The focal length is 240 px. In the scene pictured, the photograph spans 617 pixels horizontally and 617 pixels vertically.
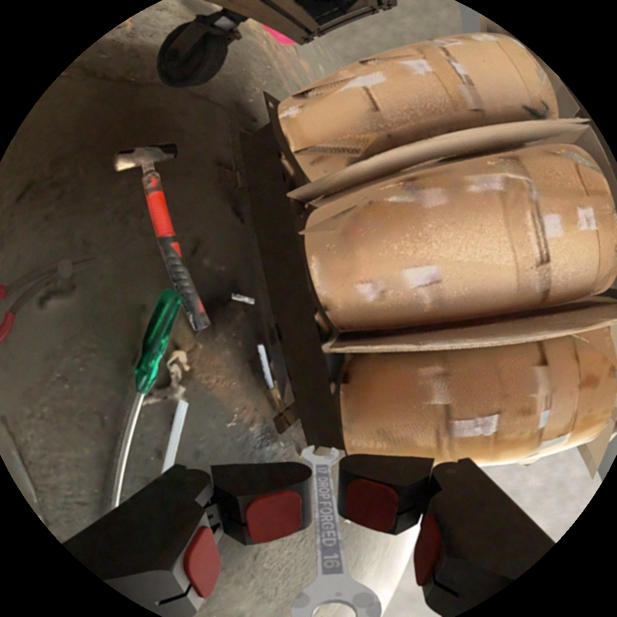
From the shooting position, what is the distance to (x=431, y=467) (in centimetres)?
9.6

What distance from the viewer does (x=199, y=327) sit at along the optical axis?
28.5 cm

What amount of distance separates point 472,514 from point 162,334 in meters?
0.295

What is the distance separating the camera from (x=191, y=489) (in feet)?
0.250

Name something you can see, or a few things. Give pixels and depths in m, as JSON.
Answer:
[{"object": "green handled screwdriver", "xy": [168, 300], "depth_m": 0.242}, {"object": "white strip", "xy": [170, 450], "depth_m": 0.227}, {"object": "red handled pliers", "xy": [82, 264], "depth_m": 0.170}, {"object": "silver open end spanner", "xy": [326, 564], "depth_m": 0.062}]

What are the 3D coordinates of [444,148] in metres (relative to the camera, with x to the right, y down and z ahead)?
(0.173, -0.202, 0.214)

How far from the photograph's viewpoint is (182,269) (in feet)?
0.887

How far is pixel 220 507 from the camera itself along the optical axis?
83 mm

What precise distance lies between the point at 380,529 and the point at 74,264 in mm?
346

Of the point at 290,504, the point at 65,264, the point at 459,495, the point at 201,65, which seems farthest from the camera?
the point at 201,65

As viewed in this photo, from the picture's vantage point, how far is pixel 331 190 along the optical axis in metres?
0.331

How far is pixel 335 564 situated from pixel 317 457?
114mm

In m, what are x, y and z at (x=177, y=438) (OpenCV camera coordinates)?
(-0.170, 0.169, 0.240)

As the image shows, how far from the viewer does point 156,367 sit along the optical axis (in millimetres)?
224

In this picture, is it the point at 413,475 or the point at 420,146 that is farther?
the point at 420,146

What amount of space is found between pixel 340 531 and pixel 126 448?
23.6cm

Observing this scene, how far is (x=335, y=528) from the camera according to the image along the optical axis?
0.292 feet

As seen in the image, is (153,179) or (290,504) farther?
(153,179)
